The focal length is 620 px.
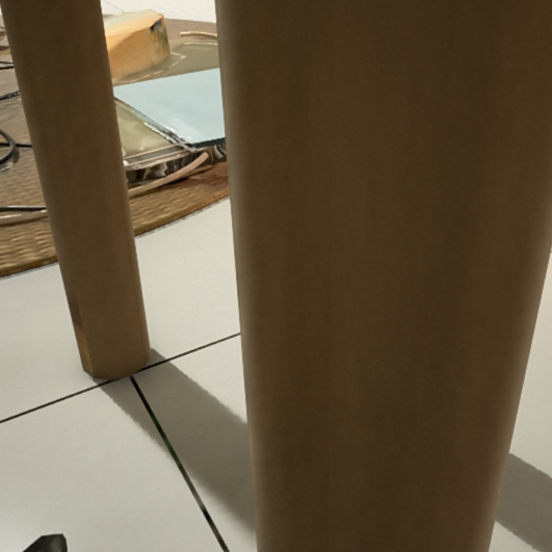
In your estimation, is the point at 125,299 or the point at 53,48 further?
the point at 125,299

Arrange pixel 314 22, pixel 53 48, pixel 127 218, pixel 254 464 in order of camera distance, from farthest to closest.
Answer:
pixel 127 218 > pixel 53 48 > pixel 254 464 > pixel 314 22

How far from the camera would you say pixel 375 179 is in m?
0.079

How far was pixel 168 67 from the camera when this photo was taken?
108.1 centimetres

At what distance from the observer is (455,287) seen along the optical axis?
0.284 feet

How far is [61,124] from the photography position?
1.229 feet

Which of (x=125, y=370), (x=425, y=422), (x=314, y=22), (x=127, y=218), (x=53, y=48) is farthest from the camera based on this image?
(x=125, y=370)

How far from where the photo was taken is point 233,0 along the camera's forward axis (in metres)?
0.081

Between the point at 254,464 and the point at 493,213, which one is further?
the point at 254,464

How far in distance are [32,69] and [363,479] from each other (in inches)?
13.02

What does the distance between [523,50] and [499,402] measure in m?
0.059

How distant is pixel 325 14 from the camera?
71 millimetres

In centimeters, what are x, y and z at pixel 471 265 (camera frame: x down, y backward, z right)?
(-0.1, -8.5, 2.7)

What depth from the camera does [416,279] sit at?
0.085m

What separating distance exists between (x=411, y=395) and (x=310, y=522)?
0.128ft

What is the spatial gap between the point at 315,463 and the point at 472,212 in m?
0.054

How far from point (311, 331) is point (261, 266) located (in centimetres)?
1.3

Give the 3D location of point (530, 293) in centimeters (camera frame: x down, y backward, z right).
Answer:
(0.3, -9.8, 4.1)

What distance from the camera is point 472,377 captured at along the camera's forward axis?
0.097 metres

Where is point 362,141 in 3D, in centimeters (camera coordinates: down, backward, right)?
(-1.7, -7.7, 1.1)

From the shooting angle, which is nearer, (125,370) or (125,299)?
(125,299)

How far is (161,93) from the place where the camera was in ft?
3.035
